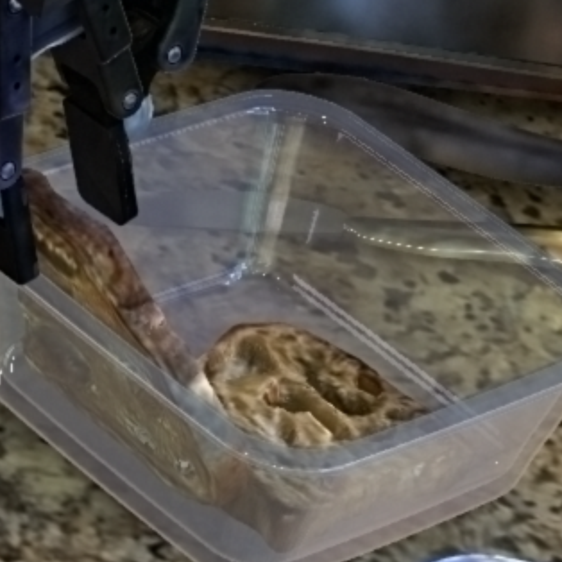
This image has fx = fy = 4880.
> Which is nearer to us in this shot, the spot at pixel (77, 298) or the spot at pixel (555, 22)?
spot at pixel (77, 298)
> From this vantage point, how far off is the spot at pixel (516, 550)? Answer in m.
1.47
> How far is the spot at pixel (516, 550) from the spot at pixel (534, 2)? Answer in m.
0.25
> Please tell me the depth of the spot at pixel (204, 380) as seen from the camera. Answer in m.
1.41
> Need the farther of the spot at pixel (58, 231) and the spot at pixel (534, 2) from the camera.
spot at pixel (534, 2)
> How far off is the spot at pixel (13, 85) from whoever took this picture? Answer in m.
1.35
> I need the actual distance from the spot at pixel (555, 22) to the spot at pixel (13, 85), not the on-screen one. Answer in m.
0.35
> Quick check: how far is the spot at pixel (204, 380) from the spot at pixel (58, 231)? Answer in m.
0.06
